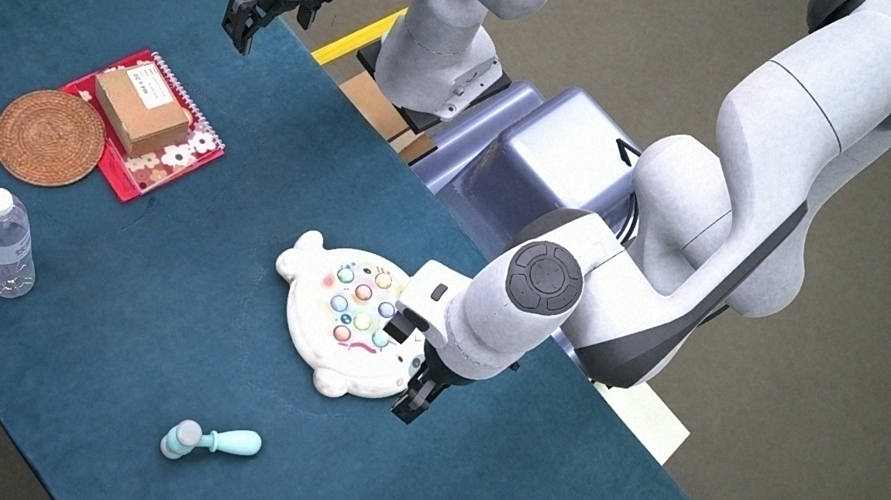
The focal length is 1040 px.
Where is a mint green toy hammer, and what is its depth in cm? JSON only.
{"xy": [180, 443], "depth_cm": 129.3}
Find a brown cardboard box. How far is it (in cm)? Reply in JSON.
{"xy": [136, 95], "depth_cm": 150.1}
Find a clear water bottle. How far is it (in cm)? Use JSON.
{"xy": [12, 251], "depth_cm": 127.7}
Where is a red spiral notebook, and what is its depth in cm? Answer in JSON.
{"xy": [121, 175], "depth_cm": 150.4}
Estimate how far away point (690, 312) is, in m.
0.968
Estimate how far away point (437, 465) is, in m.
1.437
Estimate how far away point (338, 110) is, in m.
1.654
